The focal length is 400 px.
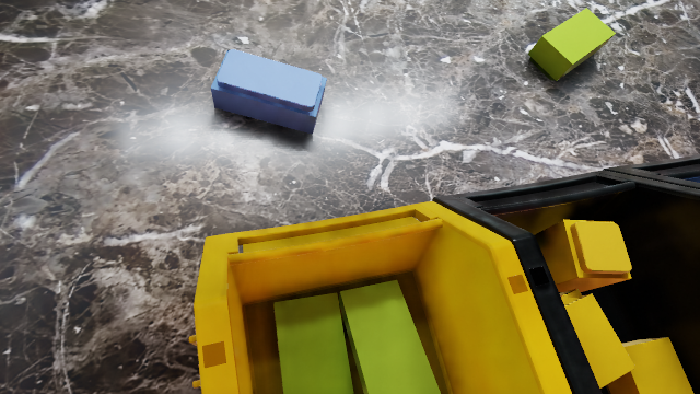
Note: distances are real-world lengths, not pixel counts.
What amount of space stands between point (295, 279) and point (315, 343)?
0.103ft

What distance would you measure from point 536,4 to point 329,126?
0.24 metres

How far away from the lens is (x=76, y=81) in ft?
0.78

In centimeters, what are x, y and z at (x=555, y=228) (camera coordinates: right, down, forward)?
(11.3, 1.7, 21.9)

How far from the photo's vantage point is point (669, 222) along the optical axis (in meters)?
0.20

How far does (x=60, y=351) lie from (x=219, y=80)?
0.16 m

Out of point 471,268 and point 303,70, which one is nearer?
point 471,268

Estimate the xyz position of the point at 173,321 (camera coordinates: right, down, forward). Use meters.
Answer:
(-0.087, 0.061, 0.196)

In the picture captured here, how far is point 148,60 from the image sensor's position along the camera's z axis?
254 mm

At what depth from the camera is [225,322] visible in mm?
127

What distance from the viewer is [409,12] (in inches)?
12.51

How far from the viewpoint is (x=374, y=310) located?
196mm

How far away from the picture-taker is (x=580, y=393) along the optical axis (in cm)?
13.8

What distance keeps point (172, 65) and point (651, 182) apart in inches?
11.49

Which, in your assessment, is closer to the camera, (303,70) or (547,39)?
(303,70)

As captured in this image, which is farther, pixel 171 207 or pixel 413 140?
pixel 413 140

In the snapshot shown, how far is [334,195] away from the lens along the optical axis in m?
0.24
